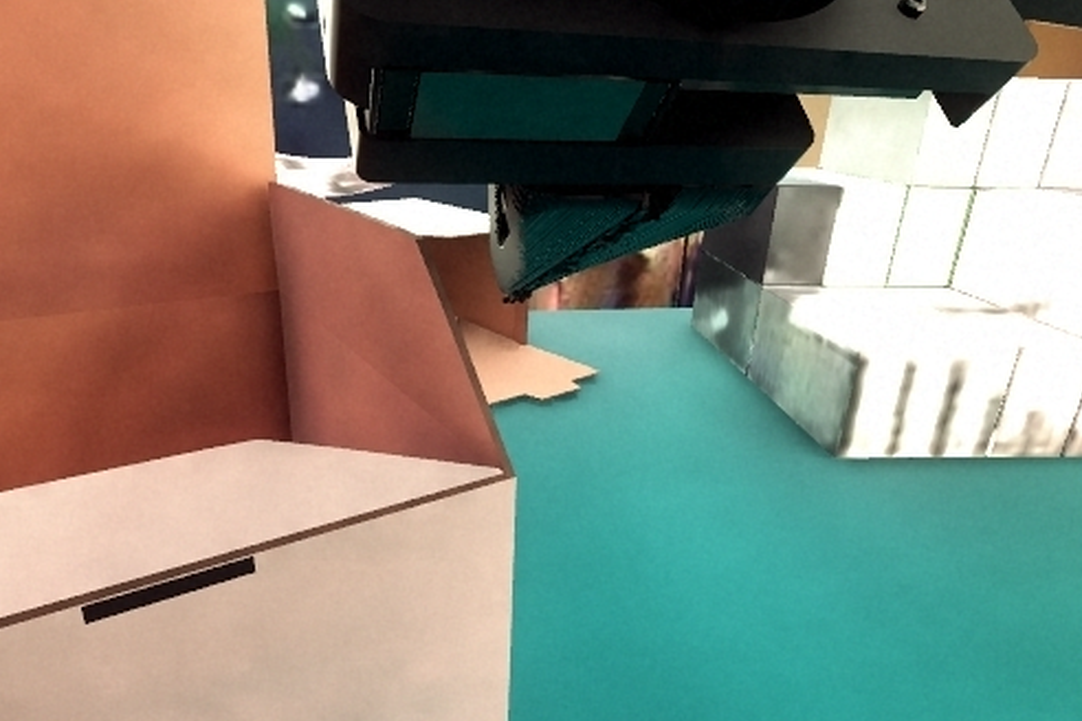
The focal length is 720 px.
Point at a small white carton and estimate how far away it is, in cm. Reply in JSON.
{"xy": [922, 260], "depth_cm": 78.0}
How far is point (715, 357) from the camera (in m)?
0.882
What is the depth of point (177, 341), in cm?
23.3
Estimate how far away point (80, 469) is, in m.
0.231
